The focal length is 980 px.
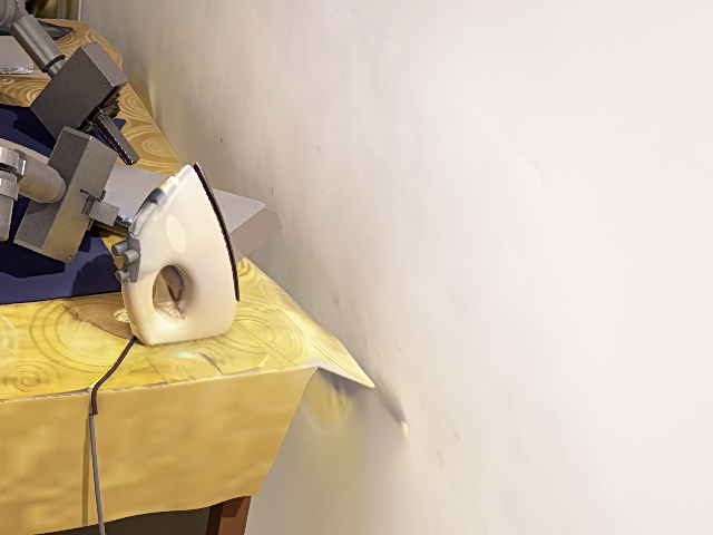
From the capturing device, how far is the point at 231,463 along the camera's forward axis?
1.318m

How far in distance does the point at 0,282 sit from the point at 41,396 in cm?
23.8

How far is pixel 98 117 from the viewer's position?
1.597 metres

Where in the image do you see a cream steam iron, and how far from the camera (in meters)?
(188,309), 1.250 meters

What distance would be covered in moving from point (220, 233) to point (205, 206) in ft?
0.135

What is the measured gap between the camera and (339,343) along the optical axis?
1.423 metres

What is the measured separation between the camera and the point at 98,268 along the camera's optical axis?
4.519ft

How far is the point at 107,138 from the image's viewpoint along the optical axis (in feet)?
5.295

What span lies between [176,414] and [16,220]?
43.5cm

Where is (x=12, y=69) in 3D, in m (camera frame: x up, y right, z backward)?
(0.389, -0.676, -1.933)

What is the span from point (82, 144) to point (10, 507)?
46.2cm

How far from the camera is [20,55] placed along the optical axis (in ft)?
6.580

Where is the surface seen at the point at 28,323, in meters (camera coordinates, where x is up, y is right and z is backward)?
(-0.071, -0.415, -1.244)

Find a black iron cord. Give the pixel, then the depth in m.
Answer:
(133,340), 1.246 m

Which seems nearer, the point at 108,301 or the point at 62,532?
the point at 108,301

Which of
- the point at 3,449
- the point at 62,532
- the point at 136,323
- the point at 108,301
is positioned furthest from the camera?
the point at 62,532

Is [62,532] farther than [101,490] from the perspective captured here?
Yes

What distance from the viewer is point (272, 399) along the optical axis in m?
1.287

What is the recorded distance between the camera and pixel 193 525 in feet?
6.820
